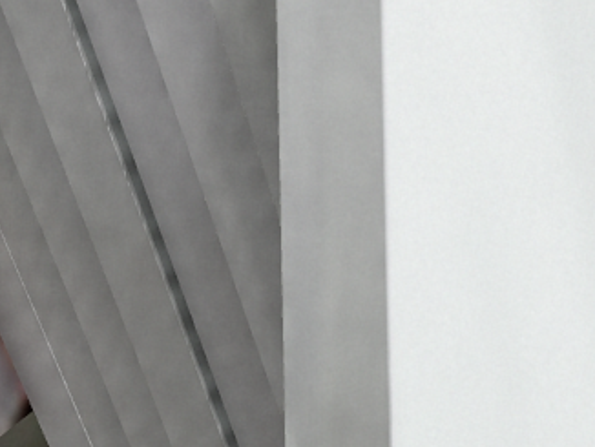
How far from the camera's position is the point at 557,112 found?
167 mm

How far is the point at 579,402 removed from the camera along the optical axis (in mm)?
171

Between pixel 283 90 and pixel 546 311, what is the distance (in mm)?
53

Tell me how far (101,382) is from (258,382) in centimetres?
4.8

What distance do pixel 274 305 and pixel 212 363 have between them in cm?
2.7

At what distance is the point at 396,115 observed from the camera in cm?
13.2

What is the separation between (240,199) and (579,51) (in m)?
0.06

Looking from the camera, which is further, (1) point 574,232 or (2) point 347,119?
(1) point 574,232

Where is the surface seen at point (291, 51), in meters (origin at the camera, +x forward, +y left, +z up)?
(0.138, 0.001, 0.021)

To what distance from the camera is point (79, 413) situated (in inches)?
10.29

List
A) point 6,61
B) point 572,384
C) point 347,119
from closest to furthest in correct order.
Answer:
1. point 347,119
2. point 572,384
3. point 6,61

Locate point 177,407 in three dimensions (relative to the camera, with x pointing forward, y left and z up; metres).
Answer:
(0.232, 0.024, -0.037)

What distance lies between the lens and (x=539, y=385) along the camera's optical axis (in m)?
0.16

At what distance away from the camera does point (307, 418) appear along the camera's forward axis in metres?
0.14

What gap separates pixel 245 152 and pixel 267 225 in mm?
14

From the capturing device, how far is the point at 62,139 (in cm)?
21.4

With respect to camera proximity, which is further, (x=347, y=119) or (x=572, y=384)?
(x=572, y=384)

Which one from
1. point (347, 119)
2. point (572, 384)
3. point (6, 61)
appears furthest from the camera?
point (6, 61)

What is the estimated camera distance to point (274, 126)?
0.18 metres

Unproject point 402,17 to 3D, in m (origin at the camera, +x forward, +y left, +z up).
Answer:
(0.133, -0.012, 0.024)

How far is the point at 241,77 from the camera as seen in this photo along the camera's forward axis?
18.2 cm
